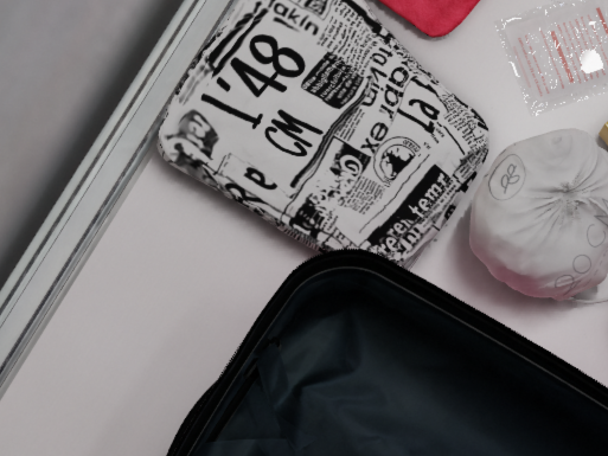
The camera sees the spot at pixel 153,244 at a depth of 1.9 m.
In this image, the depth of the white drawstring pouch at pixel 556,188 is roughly 1.8 m.
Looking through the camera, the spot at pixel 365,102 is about 1.9 m away.
